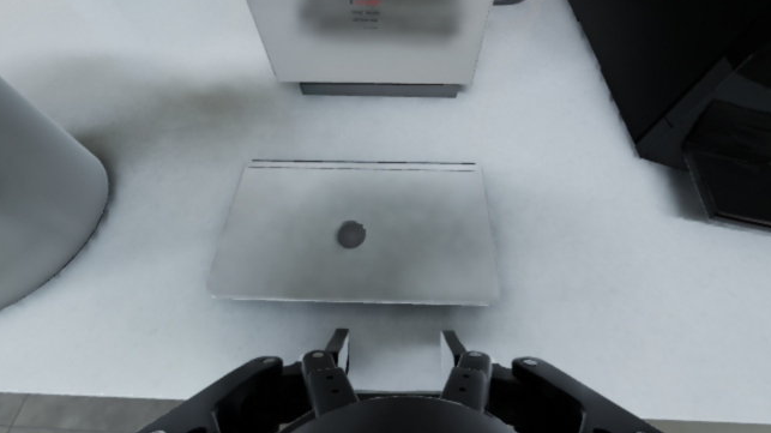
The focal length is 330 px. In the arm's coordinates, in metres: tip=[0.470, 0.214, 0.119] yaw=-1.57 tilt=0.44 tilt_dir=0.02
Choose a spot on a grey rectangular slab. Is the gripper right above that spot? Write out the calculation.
Grey rectangular slab: at (272, 222)
Spot straight below the gripper: (395, 351)
Error right in the picture ~ -0.082 m
Error up in the picture ~ 0.073 m
Picture right, in the arm's axes = (cos(yaw), sin(yaw)) = (cos(-1.57), sin(-1.57)) = (0.001, -1.000)
Picture up, in the arm's axes = (-sin(yaw), cos(yaw)) = (1.000, 0.001)
Move = error right * picture right + error up * picture up = -0.082 * (0.001, -1.000) + 0.073 * (1.000, 0.001) = (0.073, 0.082) m
New position = tip + move = (0.470, 0.214) + (0.073, 0.082) = (0.543, 0.296) m
Length of the move = sqrt(0.073**2 + 0.082**2) = 0.110 m
Lined up (within 0.02 m)? 0.110 >= 0.02, so no
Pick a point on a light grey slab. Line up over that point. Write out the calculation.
Light grey slab: at (339, 166)
Spot straight below the gripper: (395, 351)
Error right in the picture ~ -0.041 m
Error up in the picture ~ 0.118 m
Picture right, in the arm's axes = (cos(yaw), sin(yaw)) = (cos(-1.57), sin(-1.57)) = (0.001, -1.000)
Picture up, in the arm's axes = (-sin(yaw), cos(yaw)) = (1.000, 0.001)
Move = error right * picture right + error up * picture up = -0.041 * (0.001, -1.000) + 0.118 * (1.000, 0.001) = (0.118, 0.041) m
New position = tip + move = (0.470, 0.214) + (0.118, 0.041) = (0.588, 0.255) m
Length of the move = sqrt(0.118**2 + 0.041**2) = 0.125 m
Lined up already (within 0.02 m)? 0.125 >= 0.02, so no
